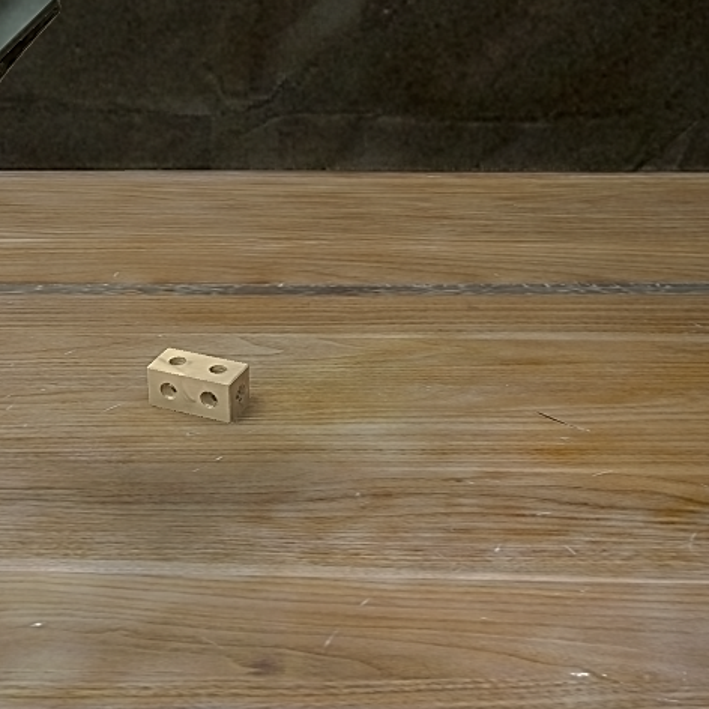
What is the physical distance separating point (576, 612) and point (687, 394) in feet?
0.836

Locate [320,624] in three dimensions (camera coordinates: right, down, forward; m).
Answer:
(-0.017, 0.139, 0.651)

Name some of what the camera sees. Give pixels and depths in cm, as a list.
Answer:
- wooden block [178,370]: 82.5 cm

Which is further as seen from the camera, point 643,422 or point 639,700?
point 643,422

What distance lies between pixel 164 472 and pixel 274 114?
1.792 feet

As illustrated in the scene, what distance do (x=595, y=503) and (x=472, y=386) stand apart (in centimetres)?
15.1

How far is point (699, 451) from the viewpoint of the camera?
80.4cm

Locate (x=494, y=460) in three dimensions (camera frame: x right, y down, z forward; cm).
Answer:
(8.7, 6.6, 79.1)

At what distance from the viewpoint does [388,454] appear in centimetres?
79.5

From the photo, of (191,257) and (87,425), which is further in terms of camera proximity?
(191,257)

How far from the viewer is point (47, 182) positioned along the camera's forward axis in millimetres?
1208

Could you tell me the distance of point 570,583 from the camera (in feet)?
2.246

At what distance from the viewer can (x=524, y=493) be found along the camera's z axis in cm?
76.0

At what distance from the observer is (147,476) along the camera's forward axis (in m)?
0.768

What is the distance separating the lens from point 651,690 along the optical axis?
0.613 meters

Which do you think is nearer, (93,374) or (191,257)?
(93,374)

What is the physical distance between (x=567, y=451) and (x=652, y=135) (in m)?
0.549

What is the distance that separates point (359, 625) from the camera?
65.0 centimetres
